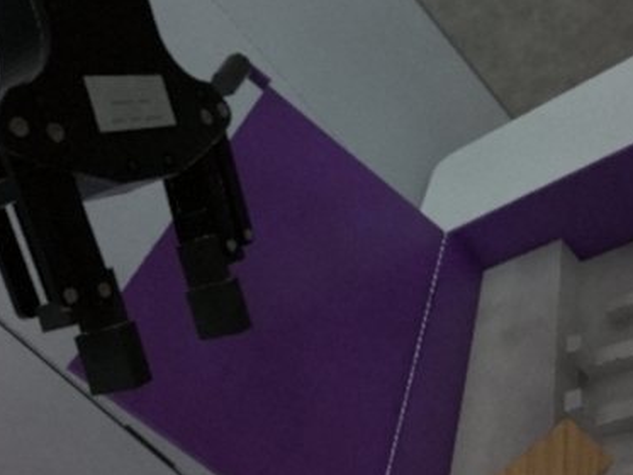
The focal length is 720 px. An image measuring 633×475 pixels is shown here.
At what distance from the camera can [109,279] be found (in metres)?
0.179

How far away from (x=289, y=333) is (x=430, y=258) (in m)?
0.126

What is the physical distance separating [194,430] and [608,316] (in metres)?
0.217

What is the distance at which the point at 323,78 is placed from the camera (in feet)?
2.579

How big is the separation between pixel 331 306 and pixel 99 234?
22.6 centimetres

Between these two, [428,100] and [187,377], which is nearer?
[187,377]

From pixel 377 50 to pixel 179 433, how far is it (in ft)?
2.317

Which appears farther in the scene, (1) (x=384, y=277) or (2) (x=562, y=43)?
(2) (x=562, y=43)

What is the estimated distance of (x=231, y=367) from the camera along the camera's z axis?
0.296 metres

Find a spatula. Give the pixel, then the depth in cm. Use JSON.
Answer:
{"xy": [554, 472], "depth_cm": 13.7}

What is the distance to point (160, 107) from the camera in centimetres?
20.5

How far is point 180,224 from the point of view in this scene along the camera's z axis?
229 millimetres

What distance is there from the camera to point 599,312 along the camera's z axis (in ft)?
1.259

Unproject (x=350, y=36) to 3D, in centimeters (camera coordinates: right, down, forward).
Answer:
(4.0, -24.2, 85.8)

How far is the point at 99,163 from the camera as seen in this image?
181 millimetres

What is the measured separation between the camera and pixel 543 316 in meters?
0.379

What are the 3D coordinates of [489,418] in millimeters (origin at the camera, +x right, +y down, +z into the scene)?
(82, 86, 352)

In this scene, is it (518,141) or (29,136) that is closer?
(29,136)
